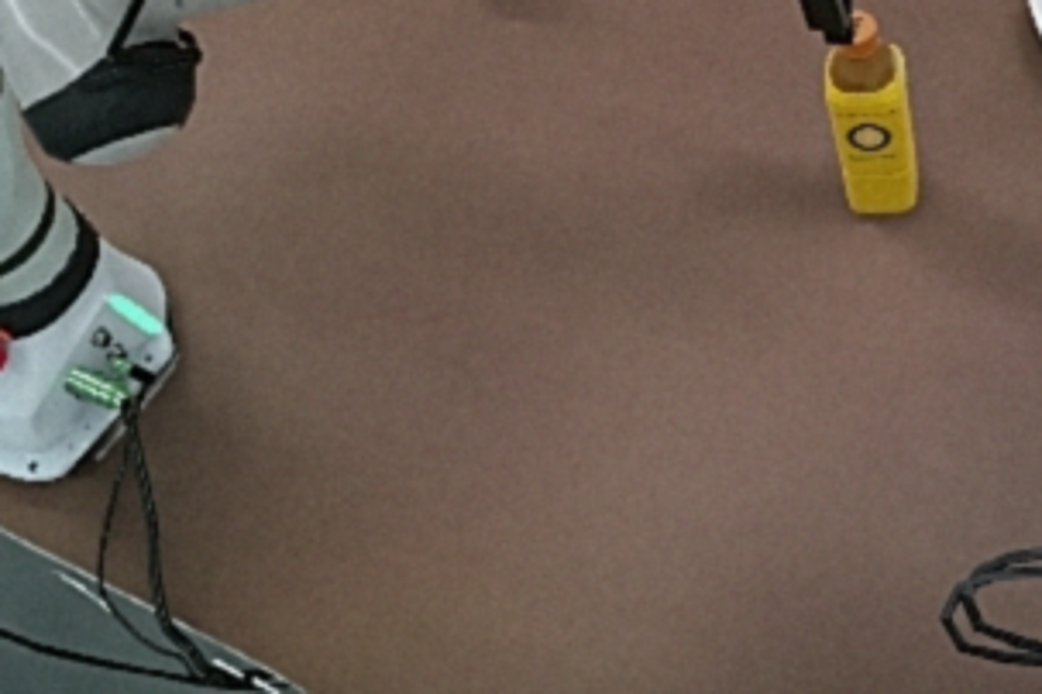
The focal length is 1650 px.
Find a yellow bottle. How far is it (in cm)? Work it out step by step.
Pixel: (854, 104)
Edge pixels: (836, 132), (910, 123)
Size in pixels = sqrt((910 - 836)^2 + (132 - 123)^2) = 75 px
True size ≈ 5.9 cm
Distance from the camera = focal length * true size / size in pixels = 1650 * 5.9 / 75 = 129.8 cm
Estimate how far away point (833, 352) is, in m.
1.36
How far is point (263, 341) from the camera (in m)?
1.49
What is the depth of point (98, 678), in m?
2.14
